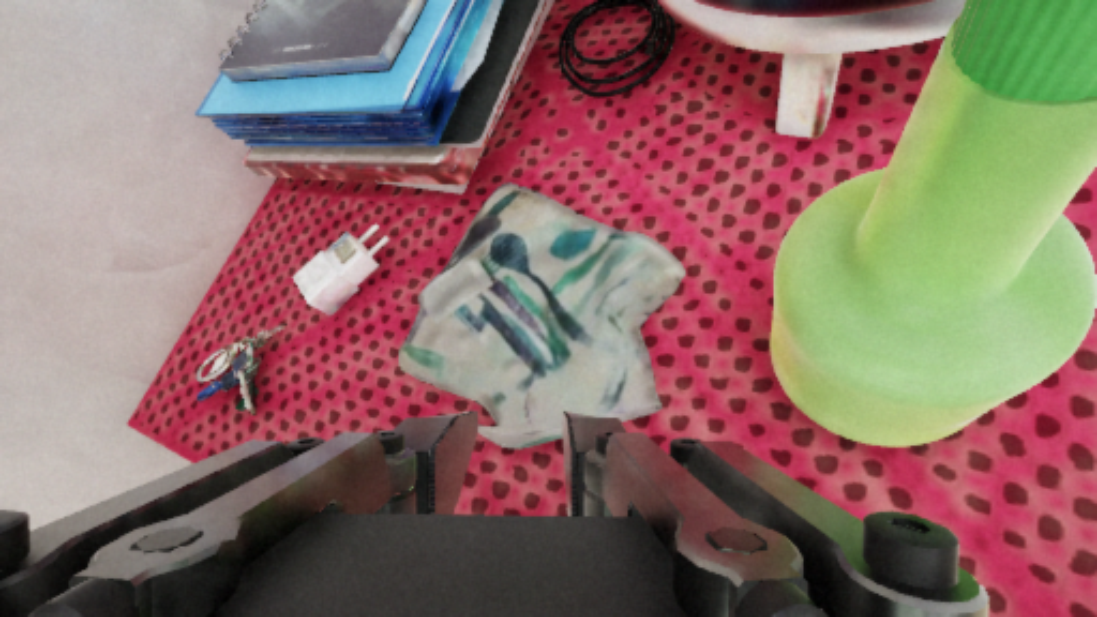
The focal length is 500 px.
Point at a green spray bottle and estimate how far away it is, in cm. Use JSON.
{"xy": [945, 283], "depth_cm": 12.6}
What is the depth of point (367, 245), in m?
0.375
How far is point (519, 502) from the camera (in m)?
0.252
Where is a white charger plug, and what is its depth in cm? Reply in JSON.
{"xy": [331, 292], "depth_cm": 34.2}
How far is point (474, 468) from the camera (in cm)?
26.9
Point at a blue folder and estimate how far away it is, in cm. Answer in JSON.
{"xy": [305, 101], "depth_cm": 33.7}
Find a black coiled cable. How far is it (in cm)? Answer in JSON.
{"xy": [575, 24], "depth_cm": 38.2}
